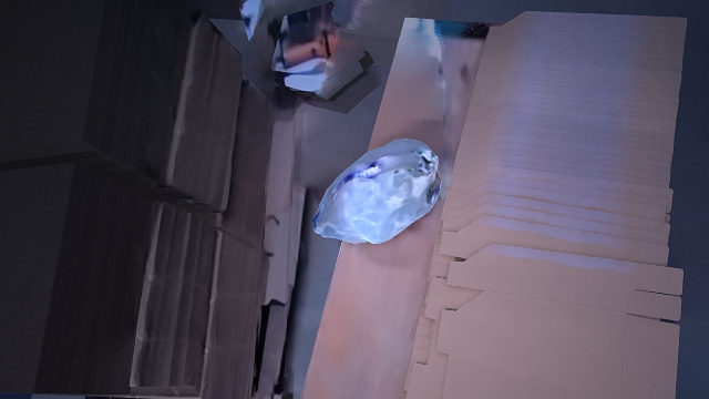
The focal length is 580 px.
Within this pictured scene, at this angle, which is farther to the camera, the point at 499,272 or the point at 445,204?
the point at 445,204

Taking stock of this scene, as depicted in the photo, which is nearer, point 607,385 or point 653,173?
point 607,385

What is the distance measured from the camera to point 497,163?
122.1 cm

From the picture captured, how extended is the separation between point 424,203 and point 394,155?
0.119 meters

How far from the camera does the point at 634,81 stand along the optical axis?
1.217 m

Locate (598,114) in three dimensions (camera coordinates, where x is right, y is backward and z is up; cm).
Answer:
(50.6, -120.3, 17.5)

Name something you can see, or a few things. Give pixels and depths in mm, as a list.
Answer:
- flat carton (572, 340): 1058 mm
- cardboard blank (630, 181): 1126 mm
- plastic bag (391, 195): 1195 mm

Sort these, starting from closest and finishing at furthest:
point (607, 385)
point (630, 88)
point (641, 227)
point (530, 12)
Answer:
point (607, 385) → point (641, 227) → point (630, 88) → point (530, 12)

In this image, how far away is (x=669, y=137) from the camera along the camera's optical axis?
1.143 meters

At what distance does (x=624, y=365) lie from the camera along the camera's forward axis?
102.1 centimetres

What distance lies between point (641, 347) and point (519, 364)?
0.212 m

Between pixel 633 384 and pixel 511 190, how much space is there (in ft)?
1.366

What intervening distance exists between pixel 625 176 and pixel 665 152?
0.090 meters

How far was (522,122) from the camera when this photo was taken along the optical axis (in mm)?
1244

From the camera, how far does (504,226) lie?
115.9 centimetres

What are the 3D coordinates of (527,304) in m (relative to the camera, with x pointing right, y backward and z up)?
(0.328, -1.099, -0.198)

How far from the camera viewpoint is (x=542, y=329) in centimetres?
107.9

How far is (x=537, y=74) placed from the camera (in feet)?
4.217
